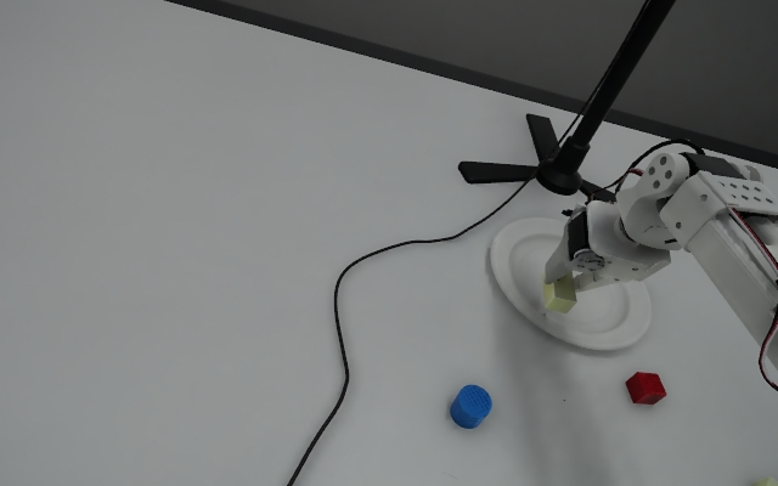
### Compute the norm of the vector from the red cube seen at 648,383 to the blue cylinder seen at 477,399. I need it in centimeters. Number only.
16.0

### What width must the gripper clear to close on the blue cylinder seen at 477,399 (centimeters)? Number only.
2.5

